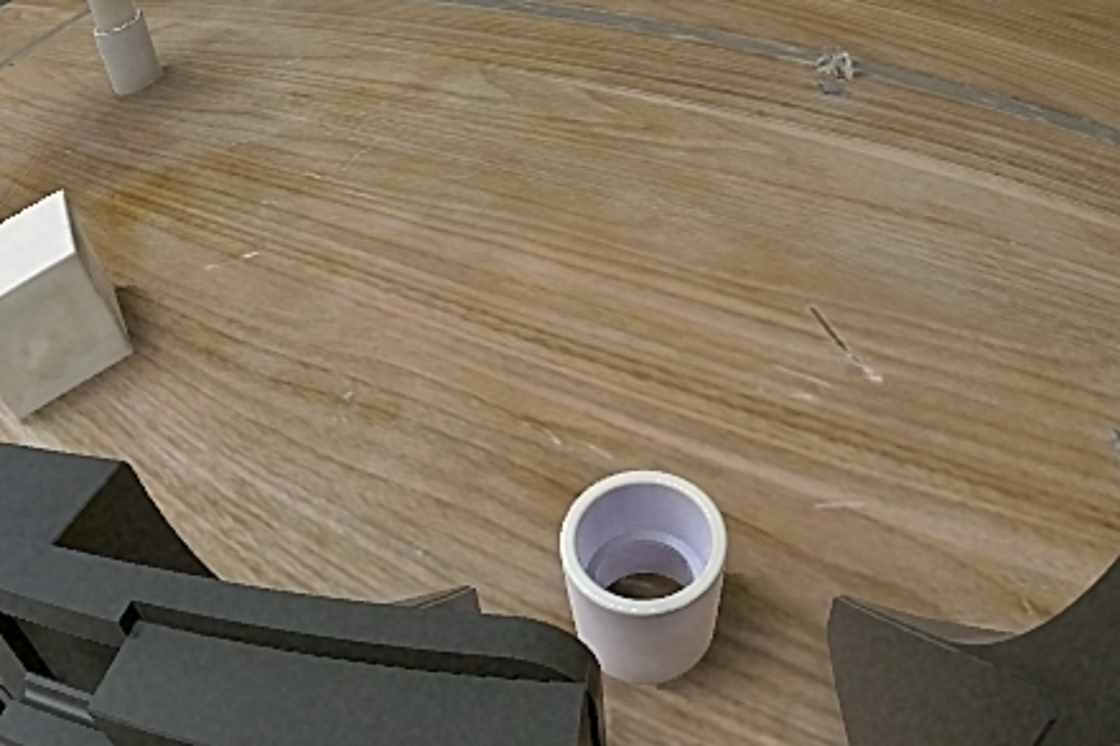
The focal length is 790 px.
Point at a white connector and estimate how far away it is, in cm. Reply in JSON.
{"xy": [632, 533], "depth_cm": 17.6}
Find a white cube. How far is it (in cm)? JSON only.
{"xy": [67, 304], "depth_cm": 21.9}
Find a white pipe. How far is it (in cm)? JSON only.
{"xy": [128, 70], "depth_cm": 39.1}
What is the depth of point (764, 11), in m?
0.441
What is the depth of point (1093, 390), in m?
0.231
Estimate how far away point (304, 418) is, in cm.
22.8
